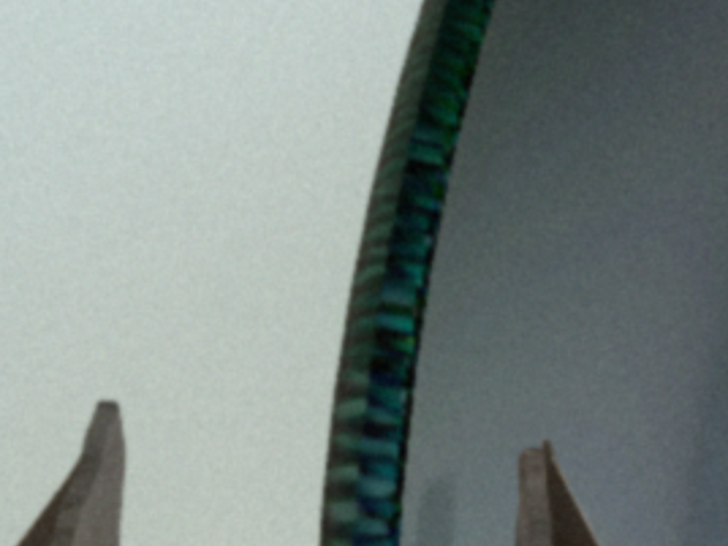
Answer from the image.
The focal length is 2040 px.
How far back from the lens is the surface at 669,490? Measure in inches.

9.2 in.

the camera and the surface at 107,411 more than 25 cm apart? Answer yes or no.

No.

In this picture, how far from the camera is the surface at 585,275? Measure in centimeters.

20.9 cm.

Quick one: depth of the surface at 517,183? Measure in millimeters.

191 mm.

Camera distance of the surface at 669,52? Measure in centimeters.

21.5 cm.

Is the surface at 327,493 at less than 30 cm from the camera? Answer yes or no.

Yes.

